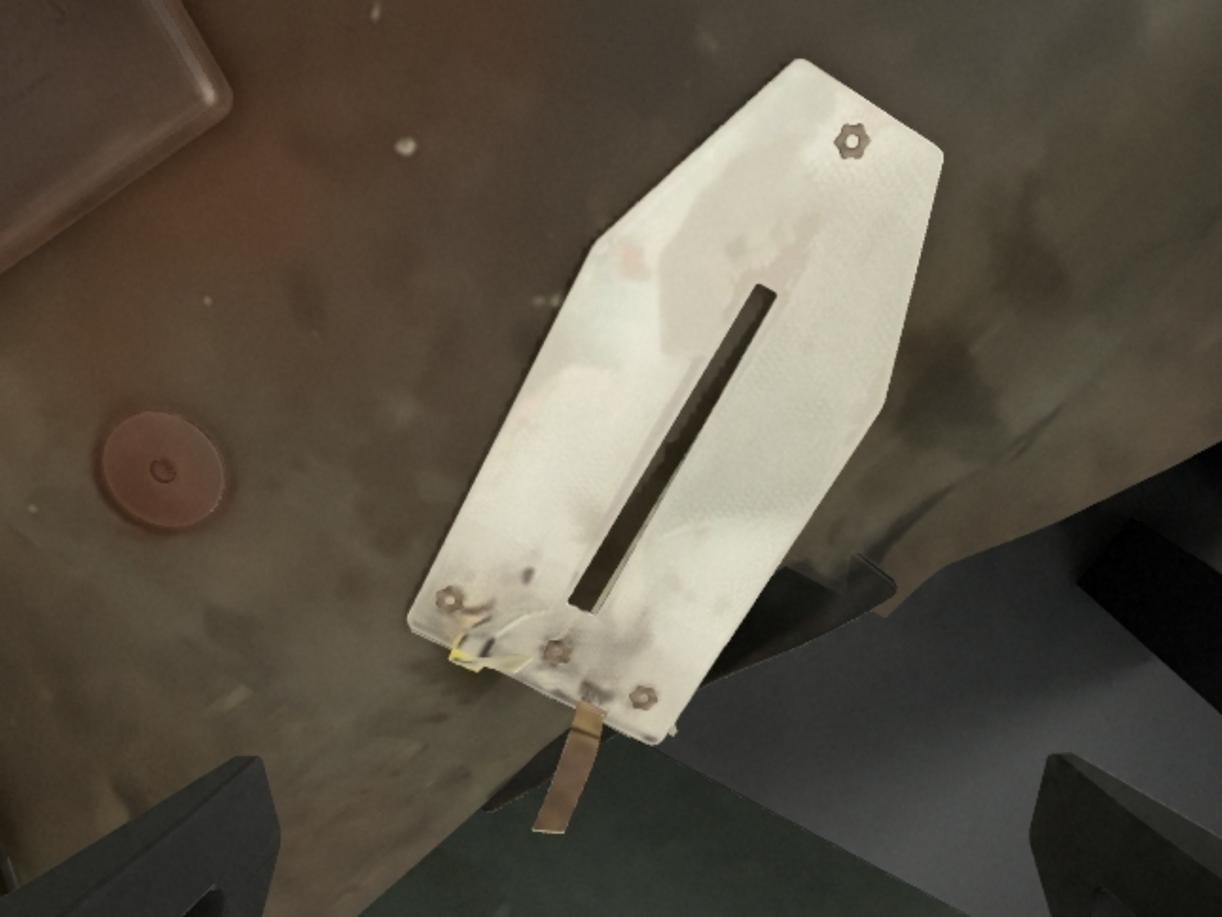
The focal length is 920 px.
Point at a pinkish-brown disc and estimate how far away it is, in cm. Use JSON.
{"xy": [186, 484], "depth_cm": 23.1}
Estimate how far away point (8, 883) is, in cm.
26.2
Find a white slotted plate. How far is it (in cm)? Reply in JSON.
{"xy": [847, 199], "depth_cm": 20.7}
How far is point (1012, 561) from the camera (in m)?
0.541
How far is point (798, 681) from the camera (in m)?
0.569
